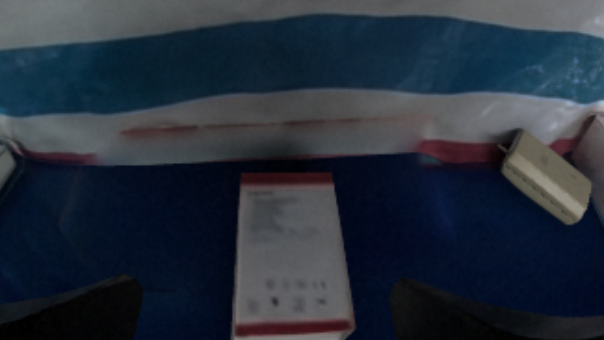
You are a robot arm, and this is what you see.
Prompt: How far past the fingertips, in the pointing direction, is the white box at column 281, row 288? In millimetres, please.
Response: 63 millimetres.

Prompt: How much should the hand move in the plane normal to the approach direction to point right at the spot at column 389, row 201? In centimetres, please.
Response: Right by 10.5 centimetres; down by 11.8 centimetres.

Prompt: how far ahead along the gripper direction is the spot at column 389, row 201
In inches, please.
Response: 6.7 inches.

